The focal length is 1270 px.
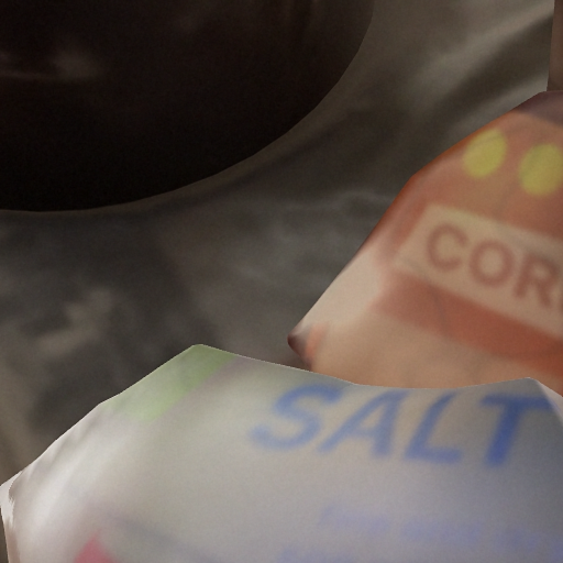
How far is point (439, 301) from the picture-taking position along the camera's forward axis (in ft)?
1.01

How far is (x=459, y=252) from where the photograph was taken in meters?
0.31

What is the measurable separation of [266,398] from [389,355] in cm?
6.7

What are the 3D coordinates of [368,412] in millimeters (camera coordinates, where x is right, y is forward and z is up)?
(16, 229, -24)

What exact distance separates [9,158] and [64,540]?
16.4cm

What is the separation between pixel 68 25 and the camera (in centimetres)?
32.3

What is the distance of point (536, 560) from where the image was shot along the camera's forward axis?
18.5cm

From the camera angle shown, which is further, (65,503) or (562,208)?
(562,208)

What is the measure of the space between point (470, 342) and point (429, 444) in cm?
9.0

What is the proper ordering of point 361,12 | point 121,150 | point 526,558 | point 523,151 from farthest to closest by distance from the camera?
point 361,12 > point 121,150 > point 523,151 > point 526,558

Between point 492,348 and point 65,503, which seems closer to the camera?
point 65,503

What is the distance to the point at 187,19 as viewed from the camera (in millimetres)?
334

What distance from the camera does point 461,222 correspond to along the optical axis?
0.32 meters

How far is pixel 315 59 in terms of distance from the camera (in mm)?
389

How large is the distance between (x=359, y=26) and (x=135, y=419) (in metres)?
0.20

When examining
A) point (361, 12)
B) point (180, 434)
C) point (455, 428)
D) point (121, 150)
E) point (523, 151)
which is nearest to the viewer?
point (455, 428)

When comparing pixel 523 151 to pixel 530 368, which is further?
pixel 523 151

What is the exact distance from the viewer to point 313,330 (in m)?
0.33

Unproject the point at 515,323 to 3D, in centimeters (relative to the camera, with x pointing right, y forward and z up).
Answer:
(5.5, 29.9, -1.0)

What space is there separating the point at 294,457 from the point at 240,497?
12 mm

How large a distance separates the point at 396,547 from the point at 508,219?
0.14m

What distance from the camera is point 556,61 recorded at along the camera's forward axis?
1.242ft

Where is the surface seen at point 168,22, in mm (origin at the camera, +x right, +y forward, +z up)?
(-30, 332, 68)
